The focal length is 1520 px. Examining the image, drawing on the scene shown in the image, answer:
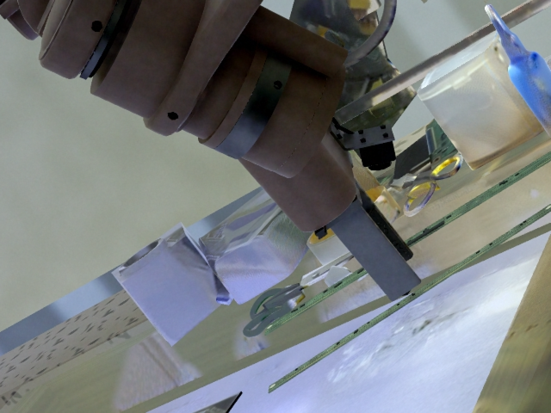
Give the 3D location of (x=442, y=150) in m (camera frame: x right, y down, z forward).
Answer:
(0.149, -0.050, 1.356)

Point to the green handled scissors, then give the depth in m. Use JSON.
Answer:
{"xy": [266, 317], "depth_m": 1.267}

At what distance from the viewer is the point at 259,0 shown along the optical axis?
67.5 centimetres

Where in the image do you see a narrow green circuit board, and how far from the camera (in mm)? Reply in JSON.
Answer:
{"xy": [531, 219], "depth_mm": 1078}

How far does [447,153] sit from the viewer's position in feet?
4.42

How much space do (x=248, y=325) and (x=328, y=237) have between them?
12.8 centimetres

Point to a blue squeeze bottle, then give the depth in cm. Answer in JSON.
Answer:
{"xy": [528, 80], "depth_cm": 117.6}

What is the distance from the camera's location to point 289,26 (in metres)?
0.72

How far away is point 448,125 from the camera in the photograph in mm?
1269

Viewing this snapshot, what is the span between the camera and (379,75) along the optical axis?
141.4cm

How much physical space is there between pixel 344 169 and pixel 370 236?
0.219ft

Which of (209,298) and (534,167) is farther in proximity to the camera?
(209,298)

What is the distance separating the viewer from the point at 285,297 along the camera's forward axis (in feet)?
4.20

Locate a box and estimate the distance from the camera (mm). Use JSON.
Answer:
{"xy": [182, 284], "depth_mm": 1430}

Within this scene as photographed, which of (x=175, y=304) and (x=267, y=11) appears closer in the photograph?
(x=267, y=11)

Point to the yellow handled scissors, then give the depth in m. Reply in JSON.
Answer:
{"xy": [427, 179], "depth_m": 1.300}

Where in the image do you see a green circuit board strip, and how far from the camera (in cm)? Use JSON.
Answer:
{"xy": [541, 159], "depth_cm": 118.0}

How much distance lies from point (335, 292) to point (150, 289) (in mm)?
255

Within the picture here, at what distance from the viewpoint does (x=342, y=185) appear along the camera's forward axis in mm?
1009

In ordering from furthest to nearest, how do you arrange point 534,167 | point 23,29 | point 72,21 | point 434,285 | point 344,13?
point 344,13 > point 534,167 > point 434,285 > point 23,29 > point 72,21

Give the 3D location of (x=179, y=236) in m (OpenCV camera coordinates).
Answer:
(-0.091, 0.028, 1.445)

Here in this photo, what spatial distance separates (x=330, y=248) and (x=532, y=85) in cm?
23.4

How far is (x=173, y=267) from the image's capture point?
4.681 feet
